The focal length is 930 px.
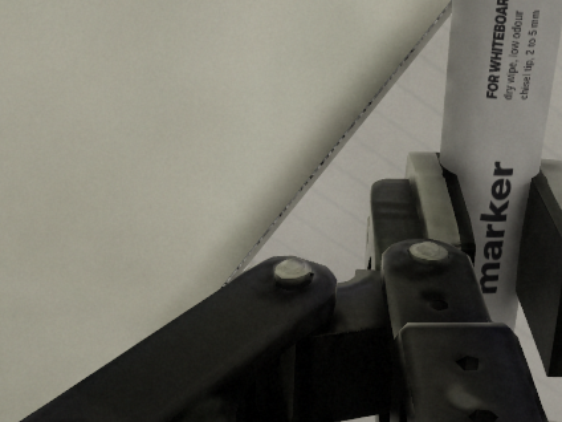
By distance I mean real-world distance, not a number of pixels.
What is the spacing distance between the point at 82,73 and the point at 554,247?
124 mm

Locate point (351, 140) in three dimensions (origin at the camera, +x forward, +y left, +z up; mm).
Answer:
(213, -16, 16)

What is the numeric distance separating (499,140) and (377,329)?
4.5 cm

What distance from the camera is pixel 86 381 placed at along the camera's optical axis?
99 mm

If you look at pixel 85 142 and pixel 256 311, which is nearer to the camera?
pixel 256 311

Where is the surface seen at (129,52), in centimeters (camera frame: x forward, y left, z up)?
(21.4, 3.5, 3.6)

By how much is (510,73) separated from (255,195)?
9.9 centimetres

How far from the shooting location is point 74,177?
22.9 centimetres

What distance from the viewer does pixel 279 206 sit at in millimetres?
230

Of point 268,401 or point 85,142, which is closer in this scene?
point 268,401

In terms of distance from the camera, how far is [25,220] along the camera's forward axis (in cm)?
23.5

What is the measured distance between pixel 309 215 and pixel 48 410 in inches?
5.23

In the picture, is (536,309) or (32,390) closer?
(536,309)

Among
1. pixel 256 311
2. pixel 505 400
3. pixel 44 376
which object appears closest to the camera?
pixel 505 400

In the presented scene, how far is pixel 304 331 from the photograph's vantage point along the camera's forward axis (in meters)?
0.113

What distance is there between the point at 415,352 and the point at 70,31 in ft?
0.470

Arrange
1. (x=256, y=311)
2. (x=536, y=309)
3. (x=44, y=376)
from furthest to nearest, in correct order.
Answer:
(x=44, y=376), (x=536, y=309), (x=256, y=311)

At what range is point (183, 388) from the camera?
9.8cm

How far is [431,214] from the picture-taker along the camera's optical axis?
0.139 m

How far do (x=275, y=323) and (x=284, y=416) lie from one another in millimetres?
18

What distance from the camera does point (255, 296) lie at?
11.4cm

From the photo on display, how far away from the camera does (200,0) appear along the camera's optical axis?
0.208 metres

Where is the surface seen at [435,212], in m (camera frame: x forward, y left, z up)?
(0.139, -0.023, 0.000)
